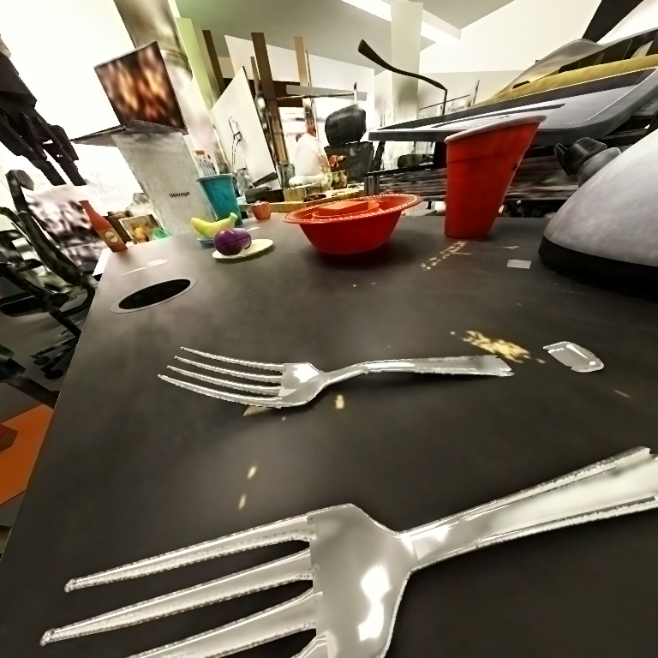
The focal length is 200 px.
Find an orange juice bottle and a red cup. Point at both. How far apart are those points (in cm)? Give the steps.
Orange juice bottle: at (112, 242), depth ≈ 48.0 cm
Red cup: at (481, 192), depth ≈ 20.2 cm
Difference across the image ≈ 69.2 cm
Depth difference = 48.0 - 20.2 = 27.8 cm
Distance = √(difference across the image² + depth difference²) = √(69.2² + 27.8²) = 74.6 cm
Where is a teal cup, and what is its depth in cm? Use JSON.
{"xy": [218, 196], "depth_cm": 53.5}
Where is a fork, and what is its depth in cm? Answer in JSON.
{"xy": [346, 559], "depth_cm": 5.1}
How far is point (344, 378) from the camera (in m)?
0.091
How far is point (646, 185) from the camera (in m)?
0.108
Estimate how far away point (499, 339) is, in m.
0.105
